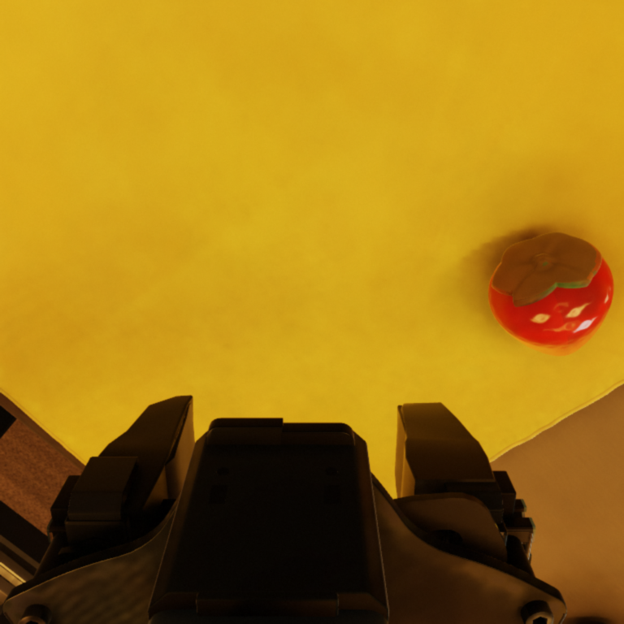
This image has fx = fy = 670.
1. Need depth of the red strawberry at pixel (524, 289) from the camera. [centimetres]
22.2 cm
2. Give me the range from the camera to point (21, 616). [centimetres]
11.8 cm
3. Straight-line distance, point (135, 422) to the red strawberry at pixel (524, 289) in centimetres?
13.3 cm
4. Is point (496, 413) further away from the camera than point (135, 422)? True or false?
true
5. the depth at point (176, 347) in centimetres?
28.3 cm
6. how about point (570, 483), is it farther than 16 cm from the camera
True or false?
true
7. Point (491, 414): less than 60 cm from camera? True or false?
true
